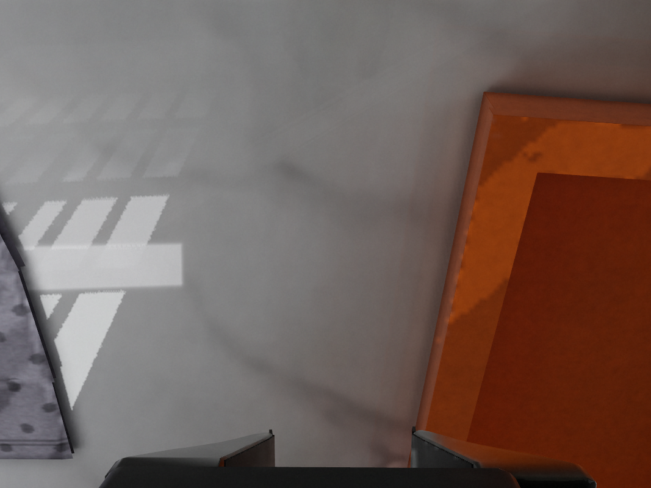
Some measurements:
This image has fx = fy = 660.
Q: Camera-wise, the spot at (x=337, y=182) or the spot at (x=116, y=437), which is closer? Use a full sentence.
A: Comparing how far the spot at (x=337, y=182) and the spot at (x=116, y=437) are from the camera, the nearer is the spot at (x=337, y=182).
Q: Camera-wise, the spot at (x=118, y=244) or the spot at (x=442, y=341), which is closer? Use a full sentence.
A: Comparing how far the spot at (x=118, y=244) and the spot at (x=442, y=341) are from the camera, the nearer is the spot at (x=442, y=341).
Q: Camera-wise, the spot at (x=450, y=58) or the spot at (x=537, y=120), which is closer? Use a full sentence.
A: Comparing how far the spot at (x=450, y=58) and the spot at (x=537, y=120) are from the camera, the nearer is the spot at (x=537, y=120).
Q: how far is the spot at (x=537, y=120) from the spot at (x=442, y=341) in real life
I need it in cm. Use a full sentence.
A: The spot at (x=442, y=341) and the spot at (x=537, y=120) sit about 11.2 cm from each other.
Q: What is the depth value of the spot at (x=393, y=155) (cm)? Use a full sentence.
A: Looking through the camera, the spot at (x=393, y=155) is about 33.3 cm away.
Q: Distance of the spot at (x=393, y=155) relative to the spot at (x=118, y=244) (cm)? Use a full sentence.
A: The straight-line distance between the spot at (x=118, y=244) and the spot at (x=393, y=155) is 15.7 cm.
